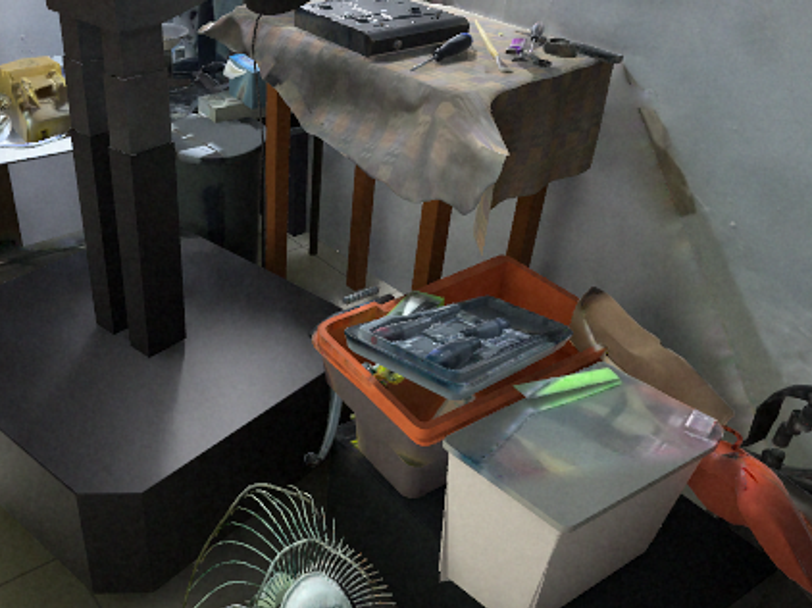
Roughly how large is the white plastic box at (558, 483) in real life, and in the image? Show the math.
True span: about 36.5 cm
Endpoints: (439, 571), (675, 398)
Span in pixels = sqrt((675 - 439)^2 + (571 - 398)^2) = 293 px
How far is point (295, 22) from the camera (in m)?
1.401
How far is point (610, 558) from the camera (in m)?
1.014
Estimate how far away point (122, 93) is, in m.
1.093
